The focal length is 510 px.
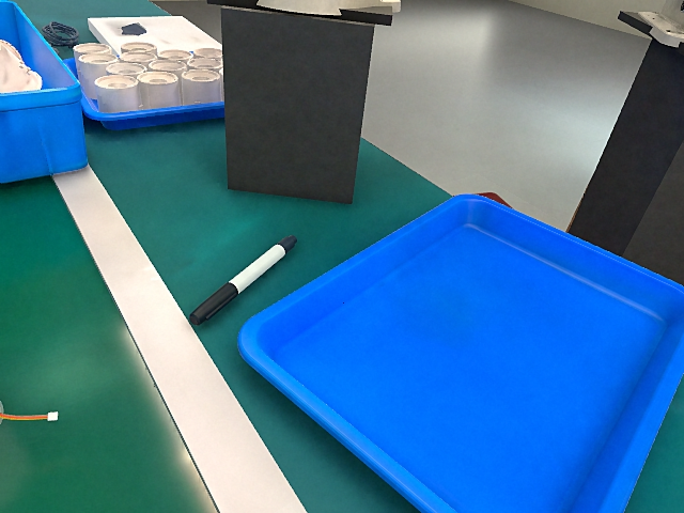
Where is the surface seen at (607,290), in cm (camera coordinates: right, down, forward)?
(25.1, 3.2, 47.8)

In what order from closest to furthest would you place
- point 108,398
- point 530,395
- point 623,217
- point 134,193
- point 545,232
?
point 108,398
point 530,395
point 545,232
point 134,193
point 623,217

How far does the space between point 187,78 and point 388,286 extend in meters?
0.438

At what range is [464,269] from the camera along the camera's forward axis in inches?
19.06

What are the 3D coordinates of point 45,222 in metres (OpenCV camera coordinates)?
(-0.291, -0.033, 0.497)

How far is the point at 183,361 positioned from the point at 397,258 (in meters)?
0.210

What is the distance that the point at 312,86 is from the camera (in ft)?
1.615

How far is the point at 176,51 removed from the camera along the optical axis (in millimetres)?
791

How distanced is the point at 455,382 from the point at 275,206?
0.916 feet

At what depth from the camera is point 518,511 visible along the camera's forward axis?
0.297 metres

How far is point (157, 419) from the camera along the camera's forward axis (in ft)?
1.094

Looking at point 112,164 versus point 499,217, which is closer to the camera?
point 499,217

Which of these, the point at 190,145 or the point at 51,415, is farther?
the point at 190,145

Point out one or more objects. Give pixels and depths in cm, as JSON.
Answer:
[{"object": "marker pen", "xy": [281, 246], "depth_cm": 46.9}, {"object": "blue tray", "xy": [570, 367], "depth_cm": 39.4}]

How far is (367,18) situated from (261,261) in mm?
241

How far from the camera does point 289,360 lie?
14.70 inches

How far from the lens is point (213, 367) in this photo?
0.363 meters

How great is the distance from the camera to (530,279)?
482 millimetres
